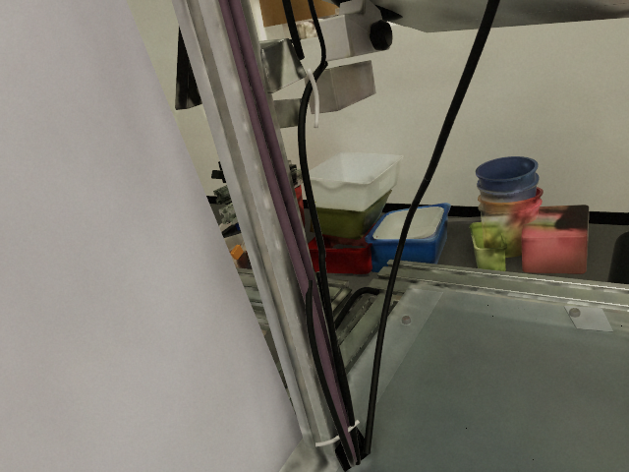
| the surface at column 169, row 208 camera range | 0.306 meters |
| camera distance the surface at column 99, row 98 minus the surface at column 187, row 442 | -0.064 meters |
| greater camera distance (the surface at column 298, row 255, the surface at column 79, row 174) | the surface at column 298, row 255 |
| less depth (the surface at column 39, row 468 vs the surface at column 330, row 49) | the surface at column 39, row 468 |
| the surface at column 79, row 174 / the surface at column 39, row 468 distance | 0.145 meters |
